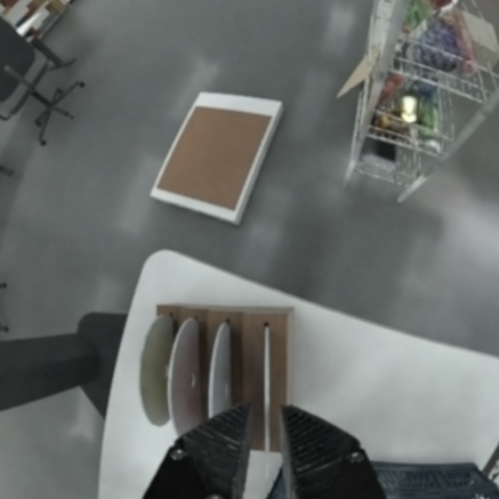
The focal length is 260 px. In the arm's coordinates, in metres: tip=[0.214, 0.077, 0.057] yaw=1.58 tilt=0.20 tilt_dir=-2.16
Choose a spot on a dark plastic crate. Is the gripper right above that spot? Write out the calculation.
Dark plastic crate: pixel (420, 496)
Going straight down, the gripper lands at: (286, 369)
Offset right in the picture ≈ 0.155 m
Offset up in the picture ≈ -0.181 m
Picture right, in the arm's axes = (cos(yaw), sin(yaw)) = (cos(1.58), sin(1.58)) = (-0.009, 1.000)
Picture up, in the arm's axes = (-sin(yaw), cos(yaw)) = (-1.000, -0.009)
Move = offset right * picture right + offset up * picture up = 0.155 * (-0.009, 1.000) + (-0.181) * (-1.000, -0.009) = (0.180, 0.157) m
Goal = tip + move = (0.214, 0.077) + (0.180, 0.157) = (0.394, 0.234) m
Distance to move = sqrt(0.180^2 + 0.157^2) = 0.239 m
Lined up (within 0.02 m)? 0.239 >= 0.02, so no
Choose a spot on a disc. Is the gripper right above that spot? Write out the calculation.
Disc: pixel (179, 401)
Going straight down, the gripper lands at: (286, 369)
Offset right in the picture ≈ -0.080 m
Offset up in the picture ≈ -0.025 m
Picture right, in the arm's axes = (cos(yaw), sin(yaw)) = (cos(1.58), sin(1.58)) = (-0.009, 1.000)
Picture up, in the arm's axes = (-sin(yaw), cos(yaw)) = (-1.000, -0.009)
Move = offset right * picture right + offset up * picture up = -0.080 * (-0.009, 1.000) + (-0.025) * (-1.000, -0.009) = (0.026, -0.080) m
Goal = tip + move = (0.214, 0.077) + (0.026, -0.080) = (0.240, -0.003) m
Distance to move = sqrt(0.026^2 + (-0.080)^2) = 0.084 m
Lined up (within 0.02 m)? 0.084 >= 0.02, so no
